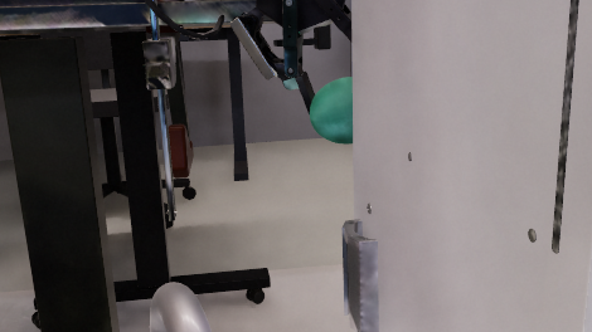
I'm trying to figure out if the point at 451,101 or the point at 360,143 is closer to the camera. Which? point at 451,101
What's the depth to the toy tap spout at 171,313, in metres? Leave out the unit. 0.263
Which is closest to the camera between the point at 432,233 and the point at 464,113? point at 464,113
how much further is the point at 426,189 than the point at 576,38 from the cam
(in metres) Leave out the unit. 0.131
